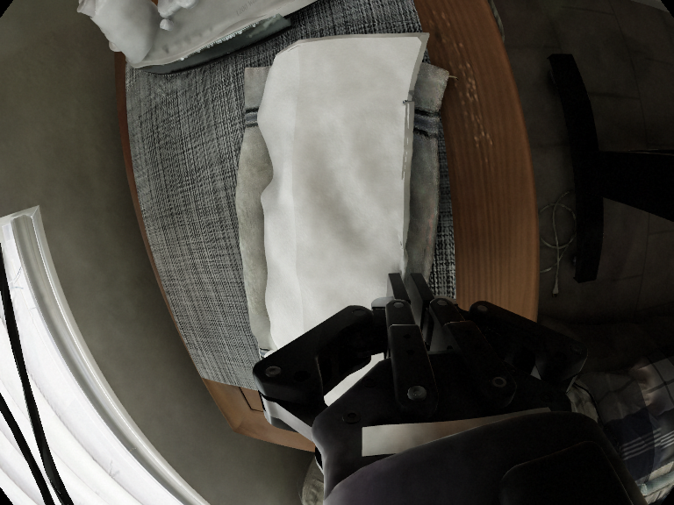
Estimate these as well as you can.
Operator: The point at (118,59) and the power cord at (554,289): how much farther off is the second one?
Robot: About 48cm.
Operator: What's farther from the viewpoint: the point at (260,286) or the point at (319,280)?
Robot: The point at (260,286).
Operator: How much distance lies between the point at (92,166) and the power cord at (554,289), point to point?
Robot: About 115cm.
